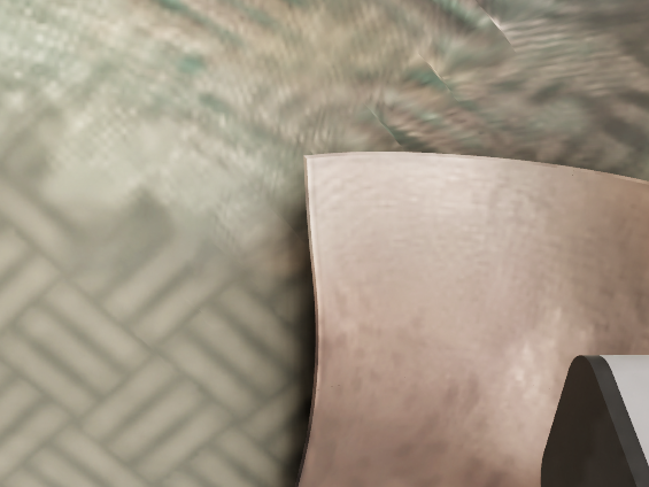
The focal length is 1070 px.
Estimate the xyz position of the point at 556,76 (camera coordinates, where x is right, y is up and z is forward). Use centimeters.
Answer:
(2.8, 2.1, 13.5)

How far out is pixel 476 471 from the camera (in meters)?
0.16

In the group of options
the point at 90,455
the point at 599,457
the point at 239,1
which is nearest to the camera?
the point at 599,457

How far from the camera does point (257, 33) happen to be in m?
0.13

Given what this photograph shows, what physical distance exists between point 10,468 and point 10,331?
0.91 inches

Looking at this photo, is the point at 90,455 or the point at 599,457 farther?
the point at 90,455

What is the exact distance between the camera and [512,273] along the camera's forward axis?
142 millimetres

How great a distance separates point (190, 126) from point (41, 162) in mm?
20

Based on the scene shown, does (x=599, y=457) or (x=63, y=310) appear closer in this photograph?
(x=599, y=457)

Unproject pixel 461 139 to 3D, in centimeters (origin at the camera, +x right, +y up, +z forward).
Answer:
(1.7, 1.3, 13.8)

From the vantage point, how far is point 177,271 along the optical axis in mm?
143

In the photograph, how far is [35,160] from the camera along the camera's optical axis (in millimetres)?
134

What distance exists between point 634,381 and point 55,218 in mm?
76

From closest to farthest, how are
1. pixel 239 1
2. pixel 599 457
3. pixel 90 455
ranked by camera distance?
pixel 599 457 → pixel 239 1 → pixel 90 455

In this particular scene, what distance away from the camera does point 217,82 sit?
0.13 meters

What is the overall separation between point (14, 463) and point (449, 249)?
2.76 inches

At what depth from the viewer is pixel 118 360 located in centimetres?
14.7

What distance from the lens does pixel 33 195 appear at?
0.447ft

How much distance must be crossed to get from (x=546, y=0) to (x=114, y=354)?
0.239ft

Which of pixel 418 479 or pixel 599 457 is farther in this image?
pixel 418 479

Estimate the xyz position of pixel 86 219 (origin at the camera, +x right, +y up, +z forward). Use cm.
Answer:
(-3.1, 0.3, 13.8)

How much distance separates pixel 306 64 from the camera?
132mm

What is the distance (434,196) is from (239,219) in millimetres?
25
